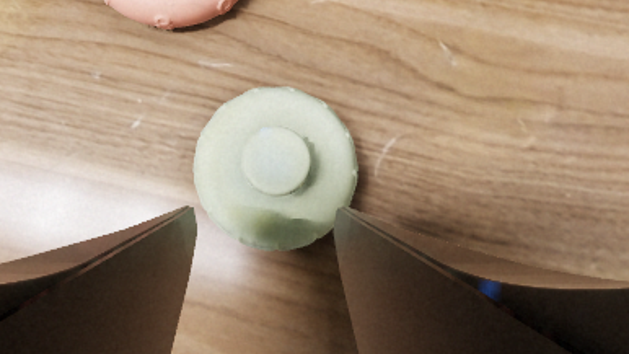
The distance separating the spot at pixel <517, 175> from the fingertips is 120 mm.
